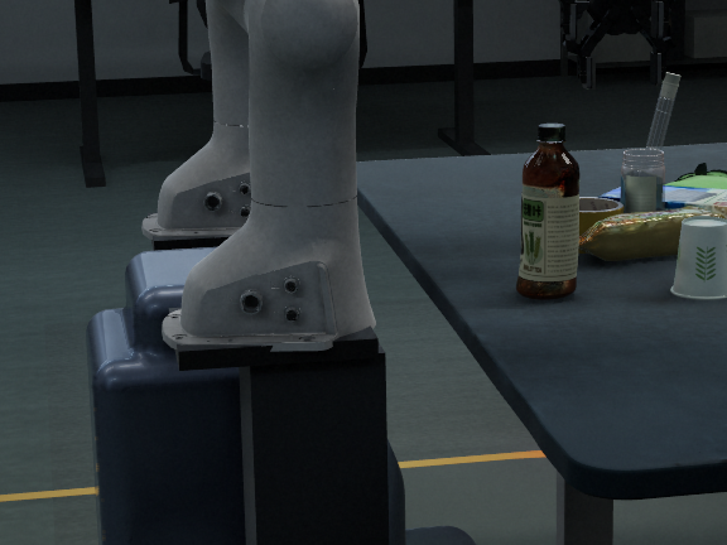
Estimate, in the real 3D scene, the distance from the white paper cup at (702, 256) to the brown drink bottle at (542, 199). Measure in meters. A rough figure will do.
0.2 meters
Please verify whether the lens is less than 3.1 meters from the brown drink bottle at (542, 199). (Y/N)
Y
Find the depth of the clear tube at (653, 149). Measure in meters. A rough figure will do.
2.3 meters
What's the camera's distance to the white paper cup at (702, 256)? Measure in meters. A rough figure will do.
2.1 meters
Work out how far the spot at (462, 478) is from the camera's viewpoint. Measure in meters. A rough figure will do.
3.7 meters
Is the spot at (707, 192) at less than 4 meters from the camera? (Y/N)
Y
